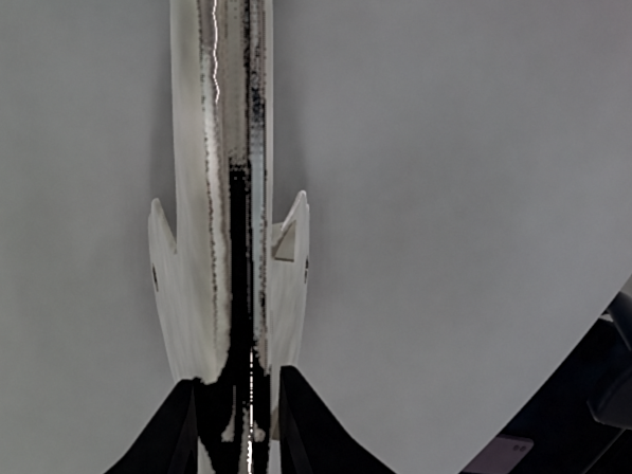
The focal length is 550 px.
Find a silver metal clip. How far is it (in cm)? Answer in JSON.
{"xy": [222, 275], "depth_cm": 7.6}
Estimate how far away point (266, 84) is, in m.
0.063
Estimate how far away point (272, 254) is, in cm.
10.7
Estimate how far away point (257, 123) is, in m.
0.065
